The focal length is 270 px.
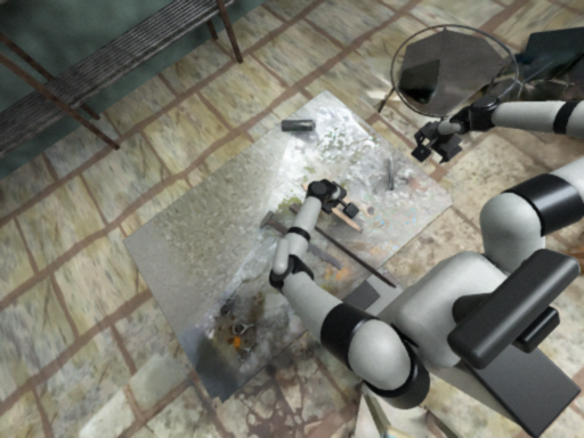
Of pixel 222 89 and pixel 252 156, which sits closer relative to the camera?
pixel 252 156

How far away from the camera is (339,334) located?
400 mm

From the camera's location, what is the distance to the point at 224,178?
1152 mm

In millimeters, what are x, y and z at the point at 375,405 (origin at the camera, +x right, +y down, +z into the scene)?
(344, 764, 1105)

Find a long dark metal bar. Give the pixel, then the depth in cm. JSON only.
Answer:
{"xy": [386, 277], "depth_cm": 91.6}

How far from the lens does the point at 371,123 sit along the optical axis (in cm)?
204.6

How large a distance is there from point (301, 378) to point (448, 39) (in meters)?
2.098

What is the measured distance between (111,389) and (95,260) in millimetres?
865

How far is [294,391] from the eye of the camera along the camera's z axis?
1.540m

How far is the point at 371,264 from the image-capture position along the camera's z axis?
965mm

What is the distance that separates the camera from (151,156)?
219.7 centimetres

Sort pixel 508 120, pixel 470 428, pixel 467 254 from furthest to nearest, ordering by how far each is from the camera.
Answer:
pixel 470 428 → pixel 508 120 → pixel 467 254

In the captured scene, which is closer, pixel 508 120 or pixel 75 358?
pixel 508 120

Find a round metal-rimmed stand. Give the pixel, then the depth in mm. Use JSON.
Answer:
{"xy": [471, 70], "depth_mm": 1431}

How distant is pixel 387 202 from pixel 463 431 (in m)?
1.323

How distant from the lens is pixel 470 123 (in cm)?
68.7

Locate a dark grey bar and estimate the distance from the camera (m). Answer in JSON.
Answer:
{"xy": [303, 127], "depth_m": 1.148}

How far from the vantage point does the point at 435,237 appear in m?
1.719

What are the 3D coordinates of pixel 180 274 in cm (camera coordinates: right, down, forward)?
(-42.9, 21.3, 103.9)

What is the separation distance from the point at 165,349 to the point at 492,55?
2540mm
